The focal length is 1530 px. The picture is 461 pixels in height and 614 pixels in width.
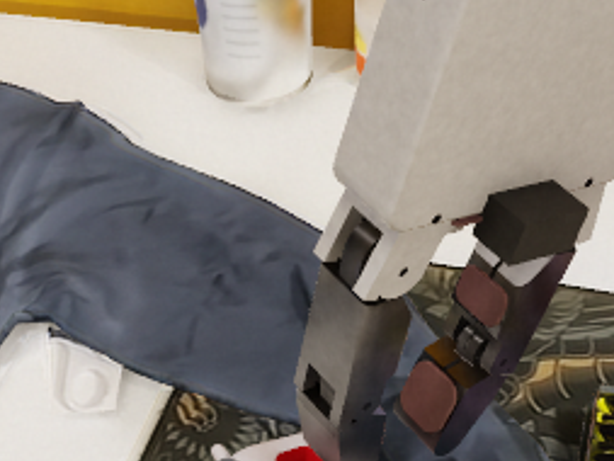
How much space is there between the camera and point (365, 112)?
2.037 feet

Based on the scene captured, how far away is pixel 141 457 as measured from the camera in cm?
85.7

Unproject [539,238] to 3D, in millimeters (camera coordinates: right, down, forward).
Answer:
(98, 4, 657)

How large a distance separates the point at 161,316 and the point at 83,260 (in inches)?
2.96

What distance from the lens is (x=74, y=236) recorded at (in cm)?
99.2

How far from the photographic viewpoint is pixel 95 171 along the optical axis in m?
1.041

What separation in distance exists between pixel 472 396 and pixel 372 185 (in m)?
0.181

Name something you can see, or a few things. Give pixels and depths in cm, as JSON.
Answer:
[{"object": "clear plastic packaging", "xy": [74, 367], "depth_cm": 90.9}, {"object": "white tumbler", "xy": [246, 66], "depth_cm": 107.8}]

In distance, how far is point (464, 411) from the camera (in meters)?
0.769

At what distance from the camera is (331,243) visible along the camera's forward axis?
2.173 ft

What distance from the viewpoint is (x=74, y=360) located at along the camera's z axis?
2.995ft

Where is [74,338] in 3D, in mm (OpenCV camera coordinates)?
(-141, 66, 924)

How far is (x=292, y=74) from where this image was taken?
1.094 meters
